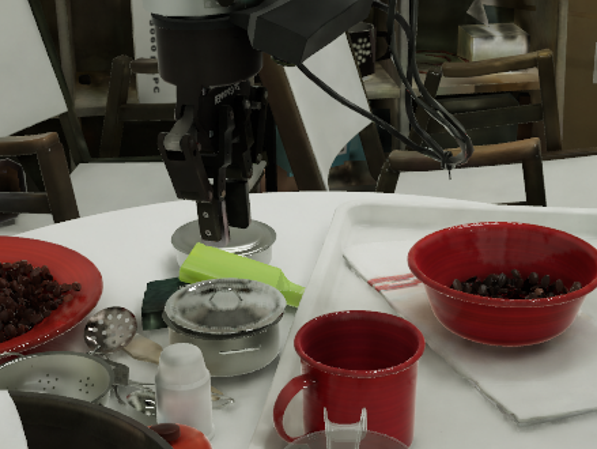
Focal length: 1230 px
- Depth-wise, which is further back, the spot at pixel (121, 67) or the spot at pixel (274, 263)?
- The spot at pixel (121, 67).
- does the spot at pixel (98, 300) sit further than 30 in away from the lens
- Yes.
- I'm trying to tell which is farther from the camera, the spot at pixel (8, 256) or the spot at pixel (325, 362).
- The spot at pixel (8, 256).
